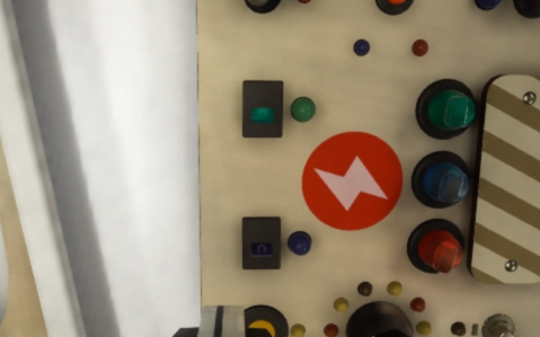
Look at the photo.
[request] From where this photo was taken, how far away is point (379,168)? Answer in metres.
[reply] Roughly 0.193 m.
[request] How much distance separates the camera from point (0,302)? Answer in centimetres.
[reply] About 21.7 cm from the camera.
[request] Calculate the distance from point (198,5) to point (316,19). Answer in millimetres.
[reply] Looks like 44 mm.
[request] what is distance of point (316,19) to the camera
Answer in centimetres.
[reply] 18.0 cm.
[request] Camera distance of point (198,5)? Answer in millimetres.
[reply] Its depth is about 176 mm.
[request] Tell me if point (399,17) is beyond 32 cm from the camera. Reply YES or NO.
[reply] NO
